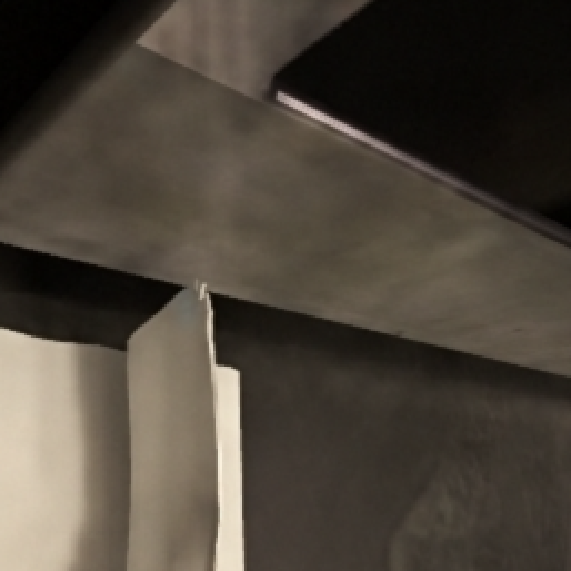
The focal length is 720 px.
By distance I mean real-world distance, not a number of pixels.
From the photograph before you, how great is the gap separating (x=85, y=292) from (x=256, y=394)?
2.06 inches

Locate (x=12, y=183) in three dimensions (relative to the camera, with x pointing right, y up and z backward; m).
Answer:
(-0.038, 0.014, -0.100)

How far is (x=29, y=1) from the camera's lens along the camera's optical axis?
9.7cm

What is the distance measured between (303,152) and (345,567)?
0.418 ft

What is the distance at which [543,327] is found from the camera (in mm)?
190

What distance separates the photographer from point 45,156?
0.094 meters

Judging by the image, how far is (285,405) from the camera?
0.615ft

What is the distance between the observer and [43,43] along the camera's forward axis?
91 millimetres

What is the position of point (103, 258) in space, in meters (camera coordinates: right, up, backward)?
(-0.033, 0.005, -0.127)

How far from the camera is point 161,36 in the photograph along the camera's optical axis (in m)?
0.076

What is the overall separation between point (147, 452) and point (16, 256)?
0.163ft

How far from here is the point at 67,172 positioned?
0.323 feet

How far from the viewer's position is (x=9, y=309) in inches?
5.52

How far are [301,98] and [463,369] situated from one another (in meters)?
0.180

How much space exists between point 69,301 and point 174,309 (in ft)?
0.126

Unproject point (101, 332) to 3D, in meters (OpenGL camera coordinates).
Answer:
(-0.040, -0.010, -0.154)

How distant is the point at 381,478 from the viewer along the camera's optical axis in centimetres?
20.6
